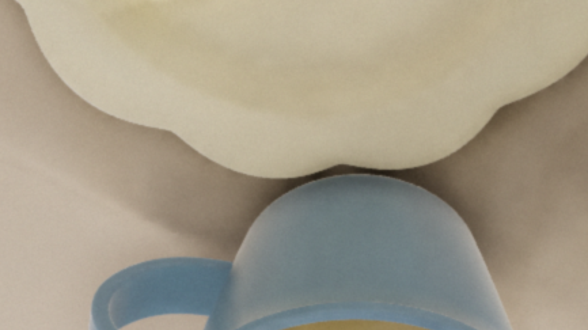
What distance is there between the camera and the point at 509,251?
0.145 m

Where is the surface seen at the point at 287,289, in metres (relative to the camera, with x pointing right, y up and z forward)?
(-0.001, -0.017, 0.108)

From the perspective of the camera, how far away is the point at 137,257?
153 mm

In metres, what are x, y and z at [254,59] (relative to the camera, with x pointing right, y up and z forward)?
(-0.006, 0.017, 0.124)

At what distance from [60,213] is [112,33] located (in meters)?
0.043

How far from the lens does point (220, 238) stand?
14.9 centimetres

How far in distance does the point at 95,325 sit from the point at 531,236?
0.261ft

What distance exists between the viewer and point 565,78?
0.124 meters

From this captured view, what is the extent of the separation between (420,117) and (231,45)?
0.104 ft

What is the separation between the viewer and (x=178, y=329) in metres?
0.164

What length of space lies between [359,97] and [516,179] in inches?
1.36

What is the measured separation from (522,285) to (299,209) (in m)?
0.052

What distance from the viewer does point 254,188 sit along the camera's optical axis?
141 mm

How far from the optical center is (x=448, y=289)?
0.108 meters

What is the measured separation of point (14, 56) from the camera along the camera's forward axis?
0.130 m

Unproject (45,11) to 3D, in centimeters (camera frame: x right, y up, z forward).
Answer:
(-3.6, 2.2, 11.9)

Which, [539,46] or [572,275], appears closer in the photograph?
[539,46]

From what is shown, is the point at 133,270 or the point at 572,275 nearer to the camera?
the point at 133,270

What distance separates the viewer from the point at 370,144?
0.127 metres

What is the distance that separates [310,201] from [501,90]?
3.6 cm
